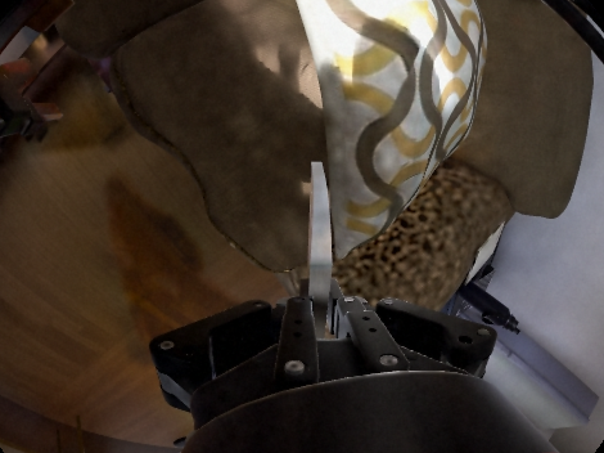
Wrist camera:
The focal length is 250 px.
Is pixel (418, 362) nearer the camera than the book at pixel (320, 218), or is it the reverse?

pixel (418, 362)

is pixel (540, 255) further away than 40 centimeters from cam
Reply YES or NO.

YES

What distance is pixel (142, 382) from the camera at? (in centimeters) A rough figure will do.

around 108 centimeters

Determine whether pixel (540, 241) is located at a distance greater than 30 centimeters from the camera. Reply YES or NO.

YES

